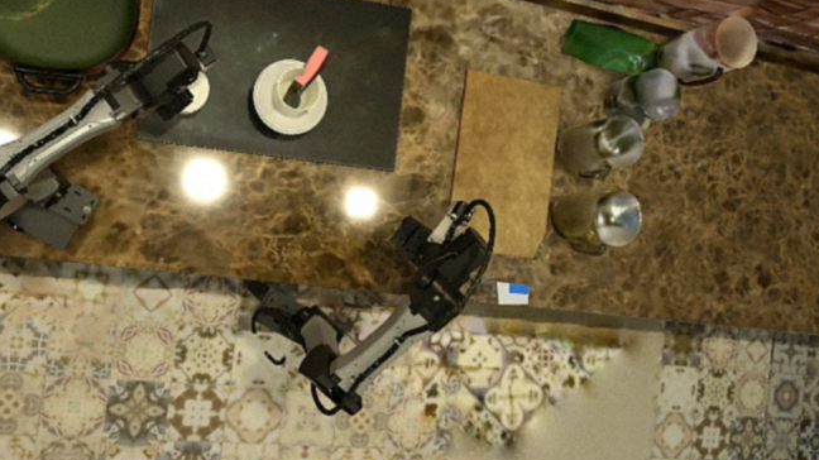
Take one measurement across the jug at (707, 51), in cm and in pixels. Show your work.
Physical span ~ 14.6 cm
Endpoints: (697, 27), (718, 78)
Span in pixels = sqrt((718 - 697)**2 + (78 - 27)**2) = 55 px
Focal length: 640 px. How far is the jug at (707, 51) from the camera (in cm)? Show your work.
Depth = focal length * physical span / span in pixels = 640 * 14.6 / 55 = 169.9 cm
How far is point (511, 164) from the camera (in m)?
1.633
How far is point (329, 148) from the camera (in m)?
1.508
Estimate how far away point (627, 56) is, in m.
1.704
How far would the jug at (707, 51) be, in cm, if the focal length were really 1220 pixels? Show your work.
Depth = focal length * physical span / span in pixels = 1220 * 14.6 / 55 = 323.9 cm
